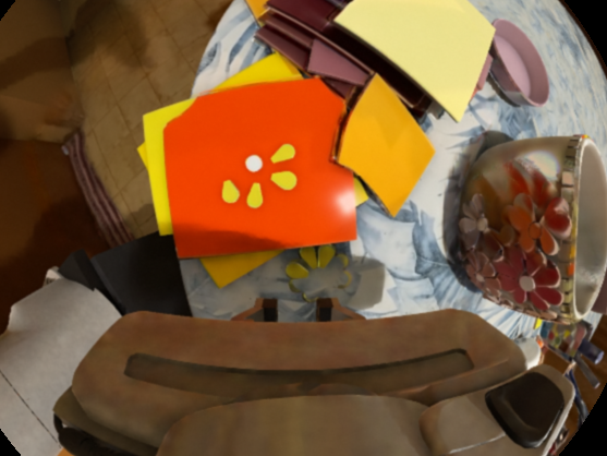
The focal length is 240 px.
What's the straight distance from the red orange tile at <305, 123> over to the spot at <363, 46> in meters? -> Straight line: 0.081 m.
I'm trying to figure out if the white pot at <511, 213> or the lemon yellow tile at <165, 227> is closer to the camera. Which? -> Pretty sure it's the white pot.
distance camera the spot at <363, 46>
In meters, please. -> Roughly 0.149 m from the viewpoint.
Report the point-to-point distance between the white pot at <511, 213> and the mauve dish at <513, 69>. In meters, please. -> Around 0.221 m, point to point.
